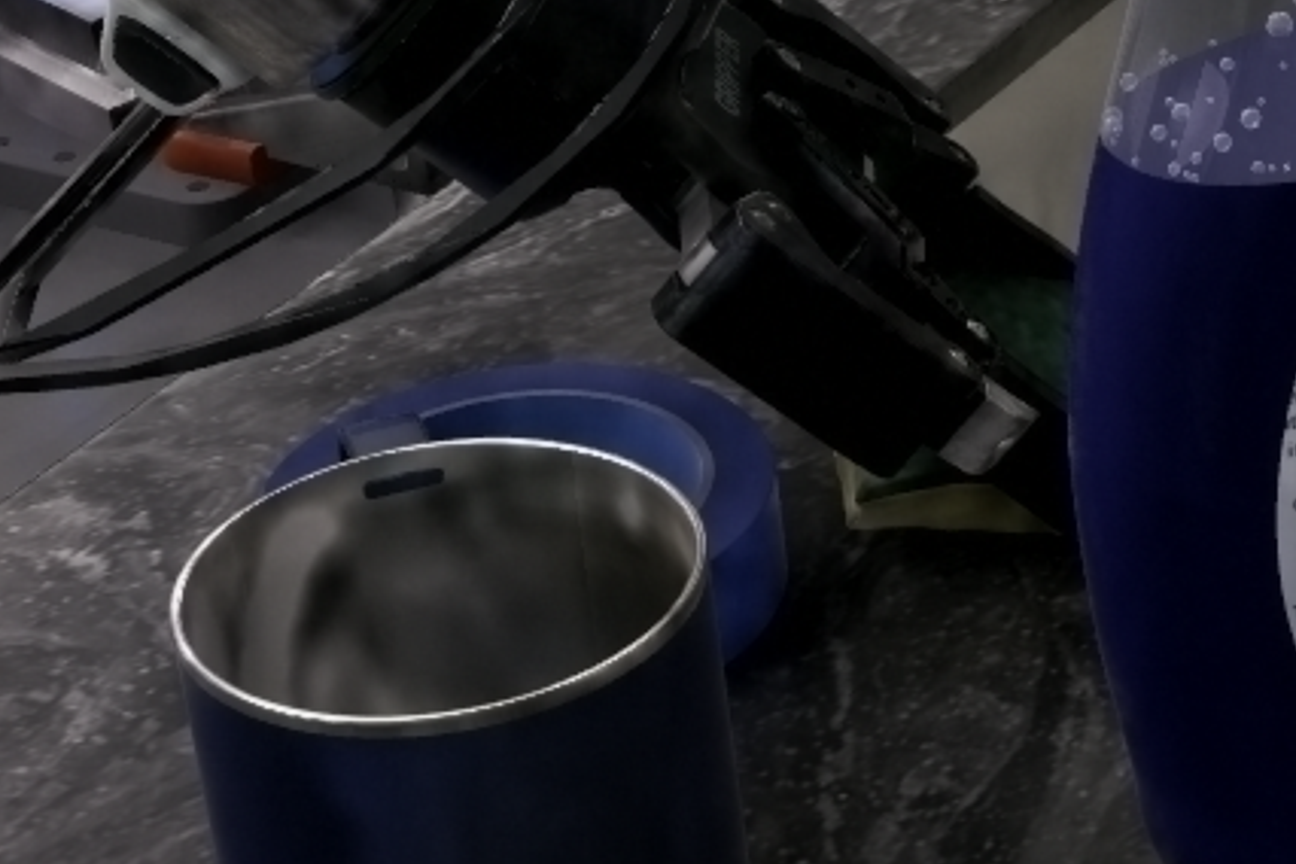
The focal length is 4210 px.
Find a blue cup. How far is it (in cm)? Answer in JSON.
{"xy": [518, 625], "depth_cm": 73.4}
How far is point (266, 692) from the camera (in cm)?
71.6
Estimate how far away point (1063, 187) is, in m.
1.134
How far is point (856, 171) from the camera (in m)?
0.825
